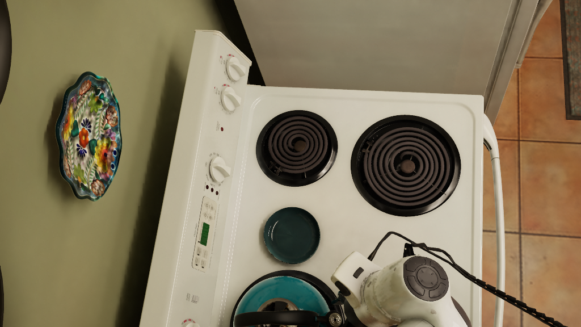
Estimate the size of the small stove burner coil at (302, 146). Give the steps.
Real span ≈ 13.9 cm
Edges: (268, 143), (326, 149)
Apparent span = √((326 − 268)² + (149 − 143)²) = 58 px
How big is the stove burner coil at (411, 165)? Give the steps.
Real span ≈ 19.2 cm
Edges: (364, 170), (449, 162)
Apparent span = √((449 − 364)² + (170 − 162)²) = 85 px
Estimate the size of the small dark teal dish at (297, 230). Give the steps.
Real span ≈ 12.7 cm
Edges: (263, 235), (320, 235)
Apparent span = 320 − 263 = 57 px
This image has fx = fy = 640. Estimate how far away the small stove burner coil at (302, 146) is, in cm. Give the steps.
Distance = focal length × real span ÷ apparent span = 640 × 13.9 ÷ 58 = 153.4 cm
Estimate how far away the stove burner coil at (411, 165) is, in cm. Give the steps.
Distance = focal length × real span ÷ apparent span = 640 × 19.2 ÷ 85 = 144.6 cm
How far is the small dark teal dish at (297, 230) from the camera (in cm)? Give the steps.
Distance = focal length × real span ÷ apparent span = 640 × 12.7 ÷ 57 = 142.6 cm
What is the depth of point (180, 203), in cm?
124.0
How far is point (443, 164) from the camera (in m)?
1.446
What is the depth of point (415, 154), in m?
1.463
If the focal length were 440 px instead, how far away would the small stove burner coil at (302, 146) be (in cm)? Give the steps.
Distance = focal length × real span ÷ apparent span = 440 × 13.9 ÷ 58 = 105.4 cm
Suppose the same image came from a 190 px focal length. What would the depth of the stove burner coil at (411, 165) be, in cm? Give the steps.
Distance = focal length × real span ÷ apparent span = 190 × 19.2 ÷ 85 = 42.9 cm
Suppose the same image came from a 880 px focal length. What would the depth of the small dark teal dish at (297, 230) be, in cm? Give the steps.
Distance = focal length × real span ÷ apparent span = 880 × 12.7 ÷ 57 = 196.1 cm
